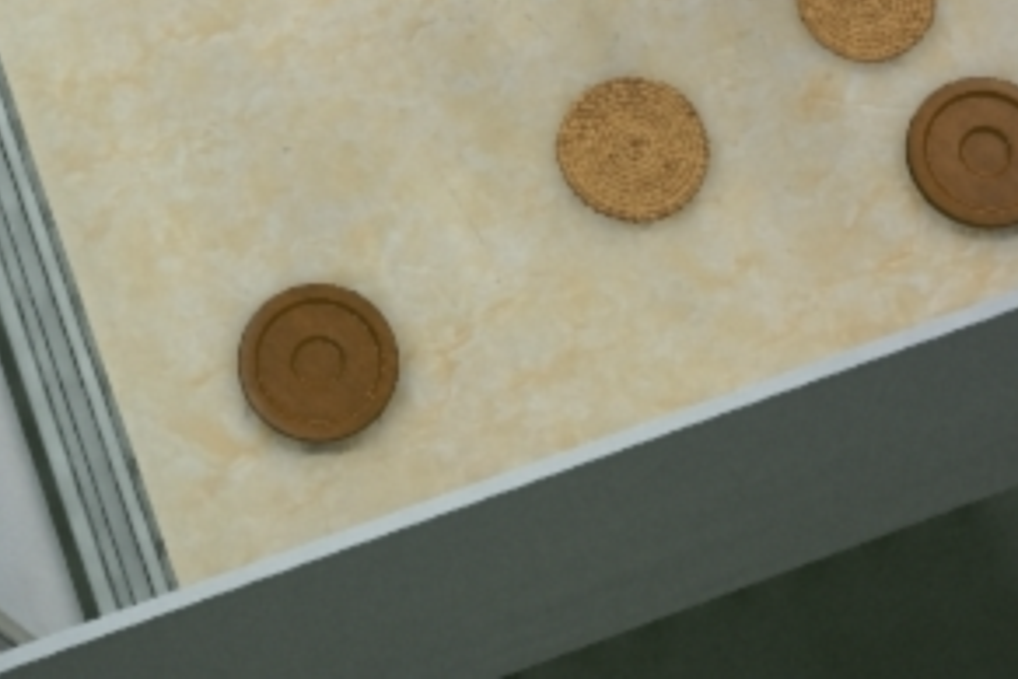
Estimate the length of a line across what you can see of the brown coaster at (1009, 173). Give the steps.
True span ≈ 11.2 cm
Edge pixels: (986, 77), (986, 230)
Apparent span = 230 - 77 = 153 px
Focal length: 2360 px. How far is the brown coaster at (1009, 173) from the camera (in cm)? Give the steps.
Distance from the camera = focal length * true span / apparent span = 2360 * 11.2 / 153 = 172.8 cm
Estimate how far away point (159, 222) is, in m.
1.66
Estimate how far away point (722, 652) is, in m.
2.31
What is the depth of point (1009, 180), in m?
1.66
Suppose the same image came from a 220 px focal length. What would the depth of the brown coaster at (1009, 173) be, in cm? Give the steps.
Distance from the camera = focal length * true span / apparent span = 220 * 11.2 / 153 = 16.1 cm
